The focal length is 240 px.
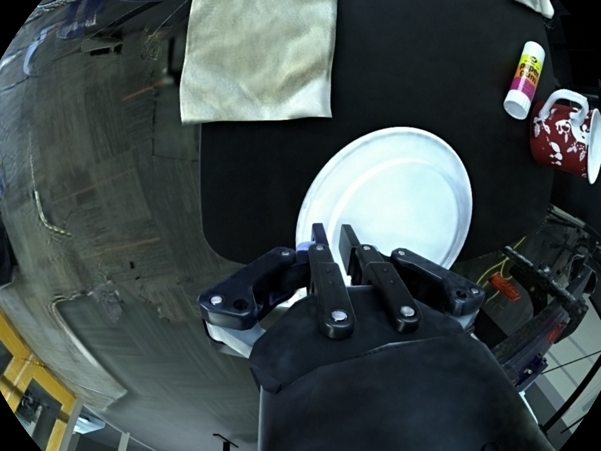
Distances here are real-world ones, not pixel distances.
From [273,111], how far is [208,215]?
94 millimetres

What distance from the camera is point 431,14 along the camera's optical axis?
5.08 inches

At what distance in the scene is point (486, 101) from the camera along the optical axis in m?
0.167

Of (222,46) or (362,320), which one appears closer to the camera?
(362,320)

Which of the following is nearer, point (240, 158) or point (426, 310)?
point (426, 310)

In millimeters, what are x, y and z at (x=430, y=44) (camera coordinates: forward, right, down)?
(142, 114, -159)

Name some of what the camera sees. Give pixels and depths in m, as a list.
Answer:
- glue stick (524,84): 0.136 m

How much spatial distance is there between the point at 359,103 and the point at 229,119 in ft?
0.318

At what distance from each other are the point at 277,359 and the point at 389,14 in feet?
0.780

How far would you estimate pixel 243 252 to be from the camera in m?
0.196

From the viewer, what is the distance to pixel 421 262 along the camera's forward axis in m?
0.115

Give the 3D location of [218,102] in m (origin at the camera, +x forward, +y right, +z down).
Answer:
(0.141, -0.057, -0.085)

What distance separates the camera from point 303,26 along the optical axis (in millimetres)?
125

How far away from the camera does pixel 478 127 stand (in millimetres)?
178

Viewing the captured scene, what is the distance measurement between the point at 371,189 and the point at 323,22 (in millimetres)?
134

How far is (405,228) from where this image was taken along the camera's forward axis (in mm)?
193

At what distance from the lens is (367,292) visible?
0.095 m

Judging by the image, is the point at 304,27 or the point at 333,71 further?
the point at 333,71
